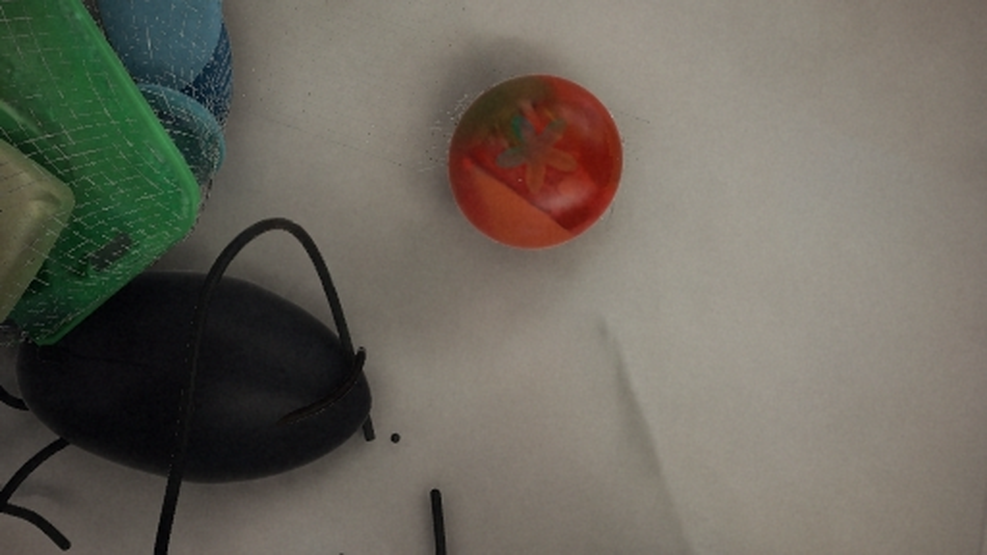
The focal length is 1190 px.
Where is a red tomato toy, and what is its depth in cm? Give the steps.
Location: (561, 184)
Endpoints: (447, 160), (622, 160)
Size in the image = 622 − 447 = 175 px
Real size ≈ 6.0 cm
Distance from the camera = focal length × real size ÷ size in the image = 1190 × 6.0 ÷ 175 = 40.8 cm
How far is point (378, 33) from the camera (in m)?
0.457
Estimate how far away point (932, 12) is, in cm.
45.2
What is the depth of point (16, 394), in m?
0.445
